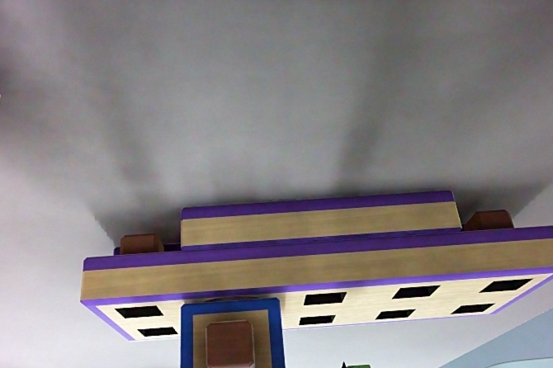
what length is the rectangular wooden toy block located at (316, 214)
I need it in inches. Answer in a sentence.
The estimated length of the rectangular wooden toy block located at (316, 214) is 3.7in.
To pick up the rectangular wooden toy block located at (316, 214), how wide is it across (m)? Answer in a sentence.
Edge to edge, the rectangular wooden toy block located at (316, 214) spans 0.015m.
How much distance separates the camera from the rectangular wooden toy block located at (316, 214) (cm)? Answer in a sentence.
Looking through the camera, the rectangular wooden toy block located at (316, 214) is about 17.2cm away.
